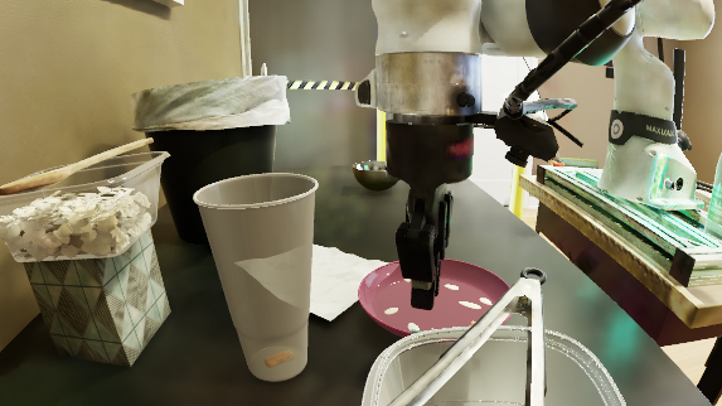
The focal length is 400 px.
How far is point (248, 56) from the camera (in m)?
1.762
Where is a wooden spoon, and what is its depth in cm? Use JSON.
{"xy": [32, 183], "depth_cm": 23.6}
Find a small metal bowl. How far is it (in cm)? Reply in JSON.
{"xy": [368, 177], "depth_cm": 88.4}
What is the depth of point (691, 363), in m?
1.115
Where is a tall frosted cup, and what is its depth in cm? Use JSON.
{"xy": [266, 265], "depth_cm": 28.5}
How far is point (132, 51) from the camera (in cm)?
72.5
